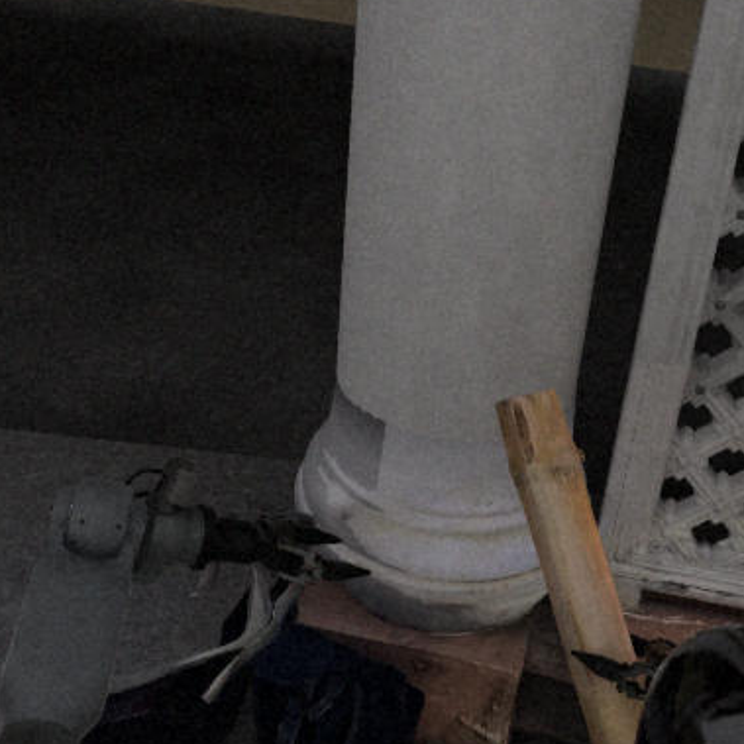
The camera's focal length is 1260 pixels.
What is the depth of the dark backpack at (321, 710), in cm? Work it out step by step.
True size ≈ 25.4 cm
Edges: (253, 710), (421, 710)
Size in the image = 421 − 253 = 168 px
Distance from the camera = focal length × true size / size in the image = 1260 × 25.4 / 168 = 190.5 cm
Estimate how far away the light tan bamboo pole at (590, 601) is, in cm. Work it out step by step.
True size ≈ 7.8 cm
Edges: (553, 612), (618, 594)
Size in the image = √((618 − 553)² + (612 − 594)²) = 67 px
Distance from the camera = focal length × true size / size in the image = 1260 × 7.8 / 67 = 146.7 cm
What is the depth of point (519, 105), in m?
1.54
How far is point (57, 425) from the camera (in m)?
2.89
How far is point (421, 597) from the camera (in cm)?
187.4
